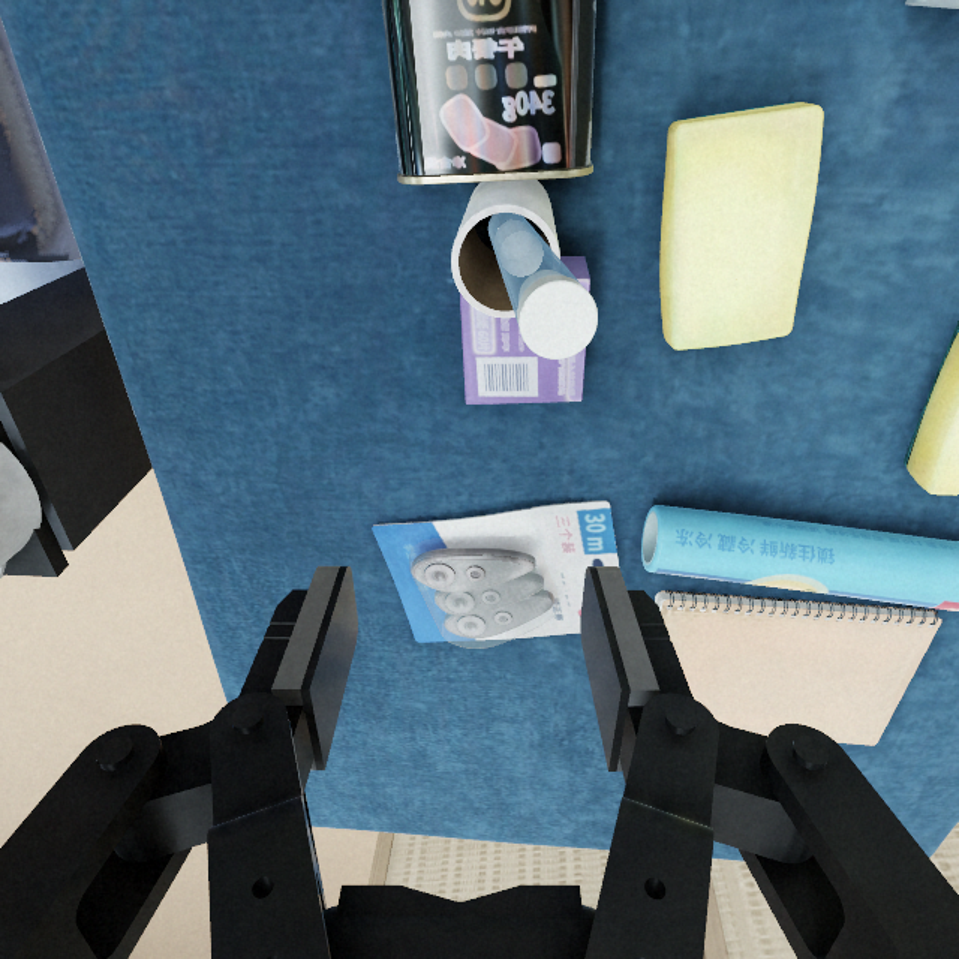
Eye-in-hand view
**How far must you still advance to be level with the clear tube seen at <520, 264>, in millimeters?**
95

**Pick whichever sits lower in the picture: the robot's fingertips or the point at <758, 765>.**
the point at <758, 765>

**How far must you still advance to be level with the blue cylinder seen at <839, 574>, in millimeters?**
215

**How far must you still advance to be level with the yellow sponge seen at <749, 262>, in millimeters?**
222

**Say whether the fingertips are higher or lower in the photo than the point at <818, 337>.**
lower

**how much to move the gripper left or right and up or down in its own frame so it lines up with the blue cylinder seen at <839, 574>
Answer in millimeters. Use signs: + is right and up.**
235, -163

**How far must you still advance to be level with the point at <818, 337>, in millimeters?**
254

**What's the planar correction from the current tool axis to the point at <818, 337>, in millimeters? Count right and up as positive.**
201, -19

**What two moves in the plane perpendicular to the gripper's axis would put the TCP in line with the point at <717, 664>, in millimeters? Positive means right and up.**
194, -289

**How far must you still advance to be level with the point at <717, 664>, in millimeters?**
258

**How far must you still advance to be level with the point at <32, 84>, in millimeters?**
280

